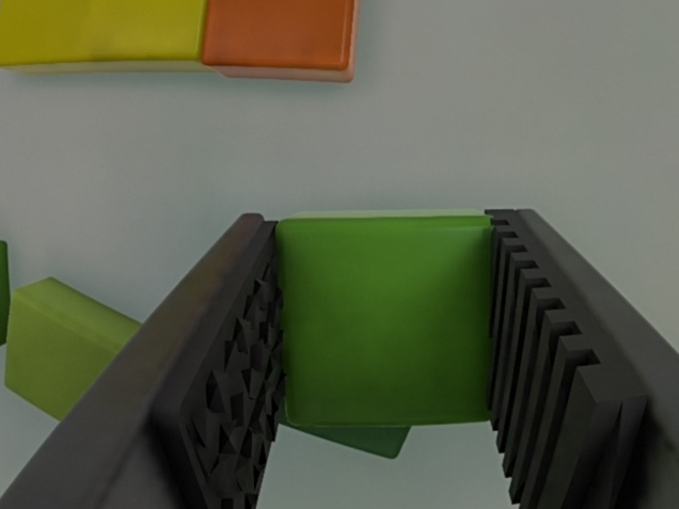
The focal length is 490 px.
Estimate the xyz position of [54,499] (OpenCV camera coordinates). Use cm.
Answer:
(-1.6, 1.4, 2.2)

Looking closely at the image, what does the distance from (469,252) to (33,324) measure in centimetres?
9.7

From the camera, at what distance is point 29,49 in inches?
3.42

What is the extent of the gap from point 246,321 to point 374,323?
0.068ft

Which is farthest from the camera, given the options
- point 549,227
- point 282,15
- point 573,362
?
point 282,15

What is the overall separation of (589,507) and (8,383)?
0.414 feet

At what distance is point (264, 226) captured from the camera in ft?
0.204

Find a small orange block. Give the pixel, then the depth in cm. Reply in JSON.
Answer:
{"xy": [308, 21], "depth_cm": 8.2}

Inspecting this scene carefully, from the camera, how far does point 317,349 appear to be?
0.063 meters

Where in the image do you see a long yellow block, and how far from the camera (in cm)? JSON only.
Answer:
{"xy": [160, 18], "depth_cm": 8.3}

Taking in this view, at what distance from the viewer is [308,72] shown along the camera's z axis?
0.287 feet

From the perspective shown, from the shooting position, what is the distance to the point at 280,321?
0.208 ft

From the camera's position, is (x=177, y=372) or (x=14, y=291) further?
(x=14, y=291)

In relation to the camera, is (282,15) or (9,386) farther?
(9,386)

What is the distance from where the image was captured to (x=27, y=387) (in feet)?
0.336

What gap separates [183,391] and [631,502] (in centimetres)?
3.3

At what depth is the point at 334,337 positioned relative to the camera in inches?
2.46

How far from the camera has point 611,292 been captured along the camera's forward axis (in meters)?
0.040

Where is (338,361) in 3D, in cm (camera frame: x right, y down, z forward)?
(0.0, 1.4, 6.3)
